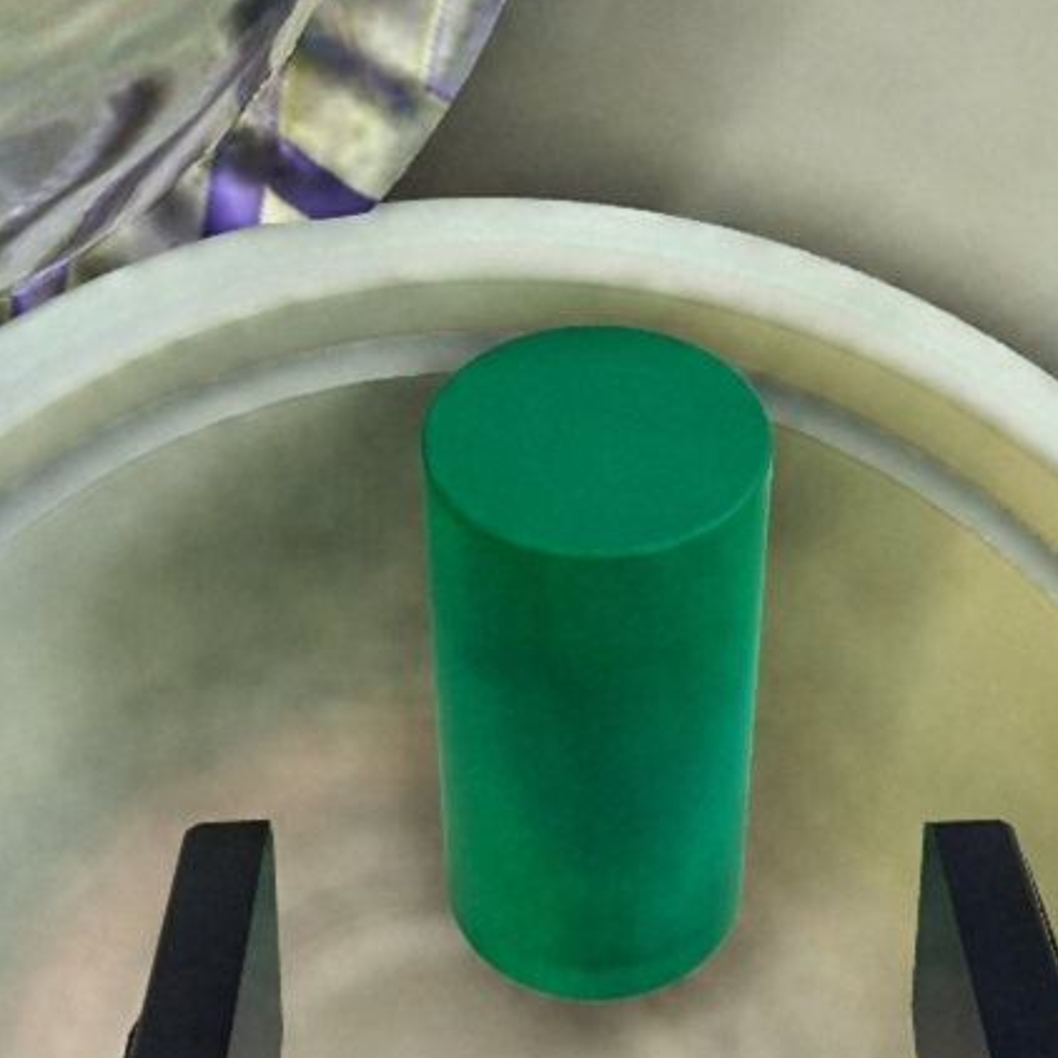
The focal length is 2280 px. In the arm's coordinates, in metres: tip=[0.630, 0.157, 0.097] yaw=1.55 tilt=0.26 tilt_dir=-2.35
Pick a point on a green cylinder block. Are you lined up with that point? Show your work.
Green cylinder block: pixel (567, 773)
Where the gripper would land: (653, 775)
Error right in the image ≈ -0.007 m
Error up in the image ≈ 0.000 m
Image right, in the arm's axes = (cos(yaw), sin(yaw)) = (cos(1.55), sin(1.55)) = (0.021, 1.000)
Image up, in the arm's axes = (-sin(yaw), cos(yaw)) = (-1.000, 0.021)
Move = error right × image right + error up × image up = -0.007 × (0.021, 1.000) + 0.000 × (-1.000, 0.021) = (0.000, -0.007) m
New position = tip + move = (0.630, 0.157) + (0.000, -0.007) = (0.630, 0.150) m
Distance to move = √(0.000² + (-0.007)²) = 0.007 m
Lined up (within 0.02 m)? 0.007 < 0.02, so yes
